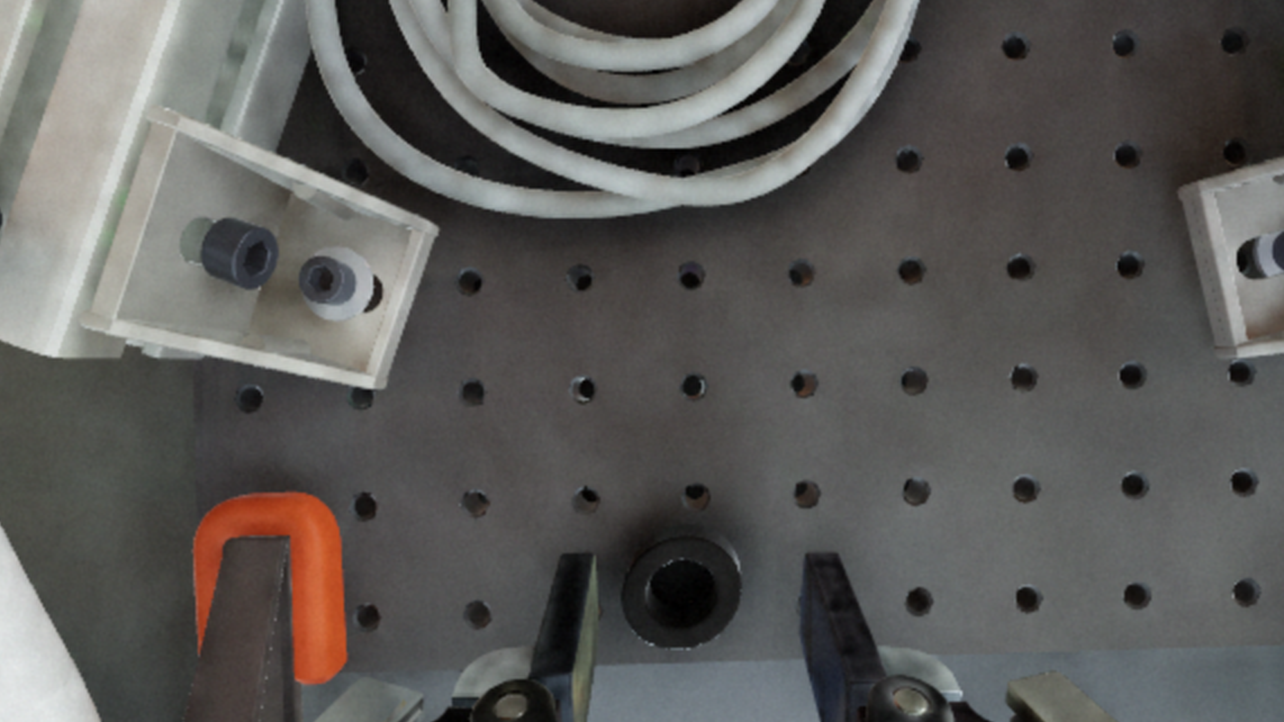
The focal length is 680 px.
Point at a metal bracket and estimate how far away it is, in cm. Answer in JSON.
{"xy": [304, 266], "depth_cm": 14.2}
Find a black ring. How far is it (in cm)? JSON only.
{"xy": [702, 549], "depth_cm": 14.6}
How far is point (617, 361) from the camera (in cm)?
15.6
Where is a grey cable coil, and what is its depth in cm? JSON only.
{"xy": [552, 46], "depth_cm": 13.9}
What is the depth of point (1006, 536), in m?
0.157
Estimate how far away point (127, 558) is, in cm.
17.0
